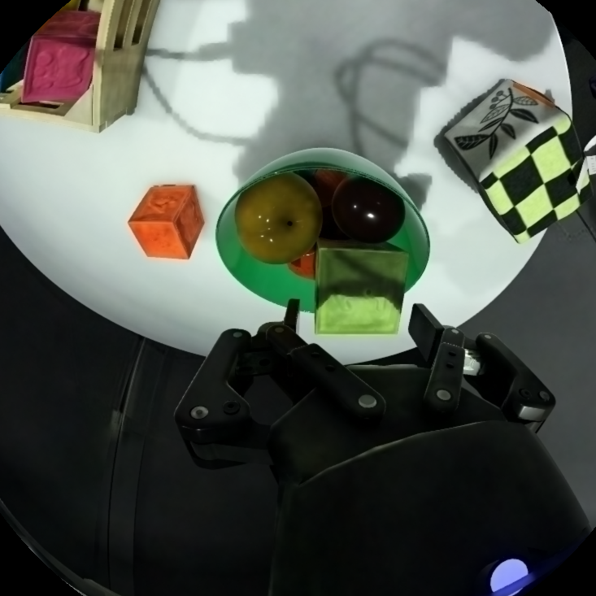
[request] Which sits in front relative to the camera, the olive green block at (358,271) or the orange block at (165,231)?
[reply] olive green block
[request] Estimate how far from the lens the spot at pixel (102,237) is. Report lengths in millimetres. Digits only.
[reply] 307
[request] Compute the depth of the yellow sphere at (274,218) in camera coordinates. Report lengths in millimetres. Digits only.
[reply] 140
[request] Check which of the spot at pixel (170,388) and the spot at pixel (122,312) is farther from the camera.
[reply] spot at pixel (170,388)
